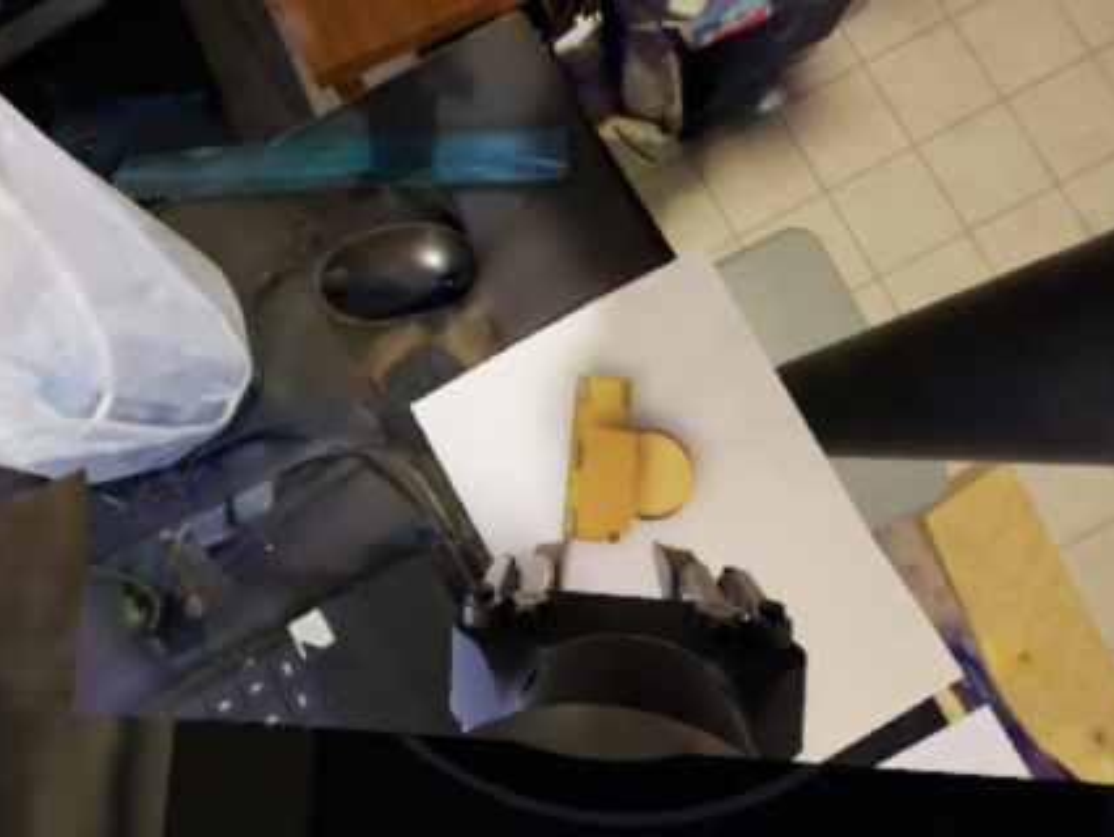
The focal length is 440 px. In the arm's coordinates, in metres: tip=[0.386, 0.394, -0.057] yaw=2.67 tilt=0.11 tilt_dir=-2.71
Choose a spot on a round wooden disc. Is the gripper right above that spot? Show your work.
Round wooden disc: at (662, 477)
Spot straight below the gripper: (606, 533)
Gap right in the picture ≈ 0.034 m
Gap up in the picture ≈ 0.035 m
Picture right, in the arm's axes = (cos(yaw), sin(yaw)) = (cos(2.67), sin(2.67)) = (-0.891, 0.454)
Picture up, in the arm's axes = (-sin(yaw), cos(yaw)) = (-0.454, -0.891)
Move = gap right × picture right + gap up × picture up = 0.034 × (-0.891, 0.454) + 0.035 × (-0.454, -0.891) = (-0.046, -0.016) m
Target = tip + move = (0.386, 0.394) + (-0.046, -0.016) = (0.340, 0.378) m
Distance to move = √((-0.046)² + (-0.016)²) = 0.049 m
Lined up (within 0.02 m)? 0.049 ≥ 0.02, so no
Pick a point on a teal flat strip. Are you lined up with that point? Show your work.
Teal flat strip: at (466, 150)
Spot straight below the gripper: (606, 533)
Gap right in the picture ≈ -0.096 m
Gap up in the picture ≈ 0.247 m
Picture right, in the arm's axes = (cos(yaw), sin(yaw)) = (cos(2.67), sin(2.67)) = (-0.891, 0.454)
Picture up, in the arm's axes = (-sin(yaw), cos(yaw)) = (-0.454, -0.891)
Move = gap right × picture right + gap up × picture up = -0.096 × (-0.891, 0.454) + 0.247 × (-0.454, -0.891) = (-0.027, -0.264) m
Target = tip + move = (0.386, 0.394) + (-0.027, -0.264) = (0.359, 0.130) m
Distance to move = √((-0.027)² + (-0.264)²) = 0.265 m
Lined up (within 0.02 m)? 0.265 ≥ 0.02, so no
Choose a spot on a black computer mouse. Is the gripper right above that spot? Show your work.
Black computer mouse: at (432, 260)
Spot straight below the gripper: (606, 533)
Gap right in the picture ≈ -0.108 m
Gap up in the picture ≈ 0.163 m
Picture right, in the arm's axes = (cos(yaw), sin(yaw)) = (cos(2.67), sin(2.67)) = (-0.891, 0.454)
Picture up, in the arm's axes = (-sin(yaw), cos(yaw)) = (-0.454, -0.891)
Move = gap right × picture right + gap up × picture up = -0.108 × (-0.891, 0.454) + 0.163 × (-0.454, -0.891) = (0.022, -0.194) m
Target = tip + move = (0.386, 0.394) + (0.022, -0.194) = (0.408, 0.200) m
Distance to move = √(0.022² + (-0.194)²) = 0.195 m
Lined up (within 0.02 m)? 0.195 ≥ 0.02, so no
